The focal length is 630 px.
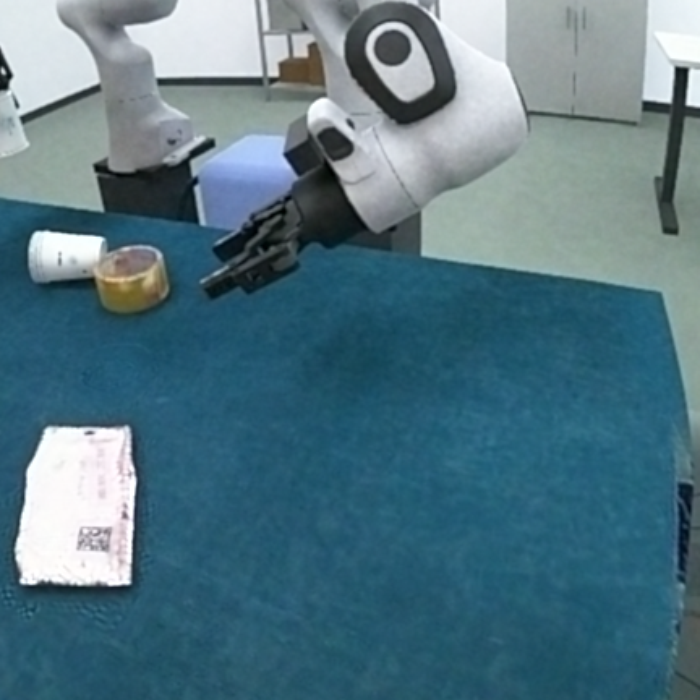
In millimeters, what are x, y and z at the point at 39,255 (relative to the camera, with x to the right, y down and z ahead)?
(-415, -118, 766)

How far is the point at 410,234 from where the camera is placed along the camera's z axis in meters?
1.03

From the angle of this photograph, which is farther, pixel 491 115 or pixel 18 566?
pixel 491 115

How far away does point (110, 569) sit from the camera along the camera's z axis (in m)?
0.44

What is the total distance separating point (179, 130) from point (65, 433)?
817 millimetres

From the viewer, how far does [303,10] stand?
0.81 metres

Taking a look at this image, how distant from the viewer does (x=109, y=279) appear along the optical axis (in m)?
0.72

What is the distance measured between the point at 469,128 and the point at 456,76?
4.5 cm

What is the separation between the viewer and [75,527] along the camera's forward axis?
1.511ft

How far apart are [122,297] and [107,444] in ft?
0.81

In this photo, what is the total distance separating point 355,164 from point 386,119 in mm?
49

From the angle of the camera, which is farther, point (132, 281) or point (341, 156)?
point (132, 281)

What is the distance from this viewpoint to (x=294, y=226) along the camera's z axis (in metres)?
0.56

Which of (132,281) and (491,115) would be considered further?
(132,281)

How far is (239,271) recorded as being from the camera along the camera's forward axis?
1.786ft

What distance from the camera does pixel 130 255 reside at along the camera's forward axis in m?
0.79

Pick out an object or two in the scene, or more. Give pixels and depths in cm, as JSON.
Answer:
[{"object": "yellow tape roll", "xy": [145, 281], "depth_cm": 73.3}, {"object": "white paper cup", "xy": [57, 260], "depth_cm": 77.4}]

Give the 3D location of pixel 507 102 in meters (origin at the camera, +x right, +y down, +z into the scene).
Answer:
(0.136, -0.200, 0.485)
